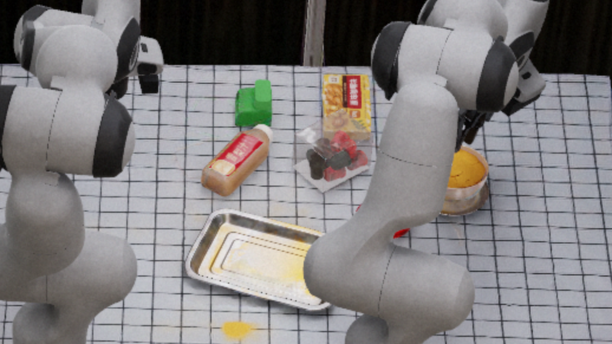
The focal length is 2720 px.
Which one is more in the foreground, the green toy block seen at (256,98) or pixel (52,337)?

pixel (52,337)

Please report the distance between the lens and the clear plastic box seen at (351,140). Roughly is fine.

~4.6 metres

Distance of pixel (527,266) relative to the green toy block seen at (256,98)? Roughly is fine.

~0.6 metres

Need depth of the bottle seen at (235,161) from the camera. Roughly is fine.

~4.6 metres

distance from camera to pixel (527,266)? Roughly is fine.

~4.5 metres

